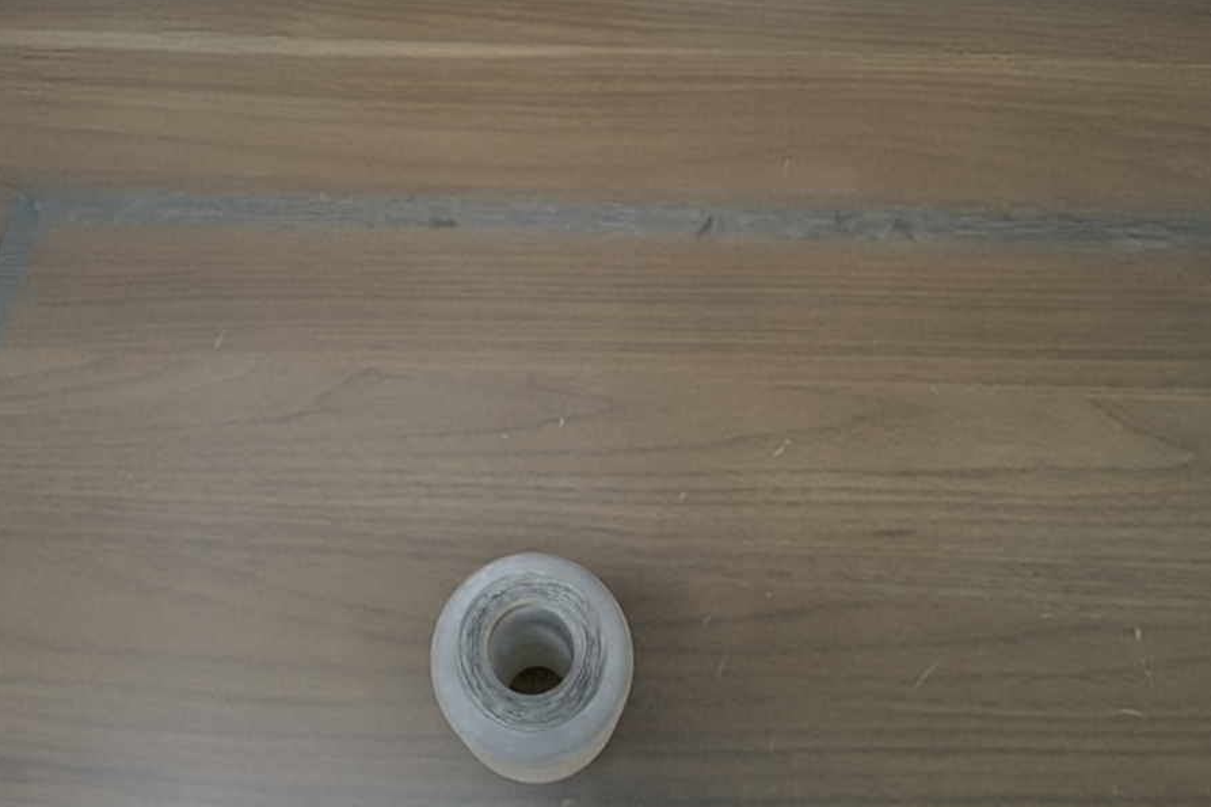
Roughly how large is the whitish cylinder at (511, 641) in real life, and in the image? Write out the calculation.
Real size ~ 5.0 cm
Edges: (457, 587), (610, 740)
Size in pixels = sqrt((610 - 457)**2 + (740 - 587)**2) = 216 px
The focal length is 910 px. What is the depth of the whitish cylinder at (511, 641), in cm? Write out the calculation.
Depth = focal length * real size / size in pixels = 910 * 5.0 / 216 = 21.1 cm
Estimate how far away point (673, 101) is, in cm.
42.7
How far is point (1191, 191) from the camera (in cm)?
39.7
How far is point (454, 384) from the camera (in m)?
0.358
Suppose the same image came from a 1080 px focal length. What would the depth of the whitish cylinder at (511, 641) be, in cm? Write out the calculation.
Depth = focal length * real size / size in pixels = 1080 * 5.0 / 216 = 25.0 cm
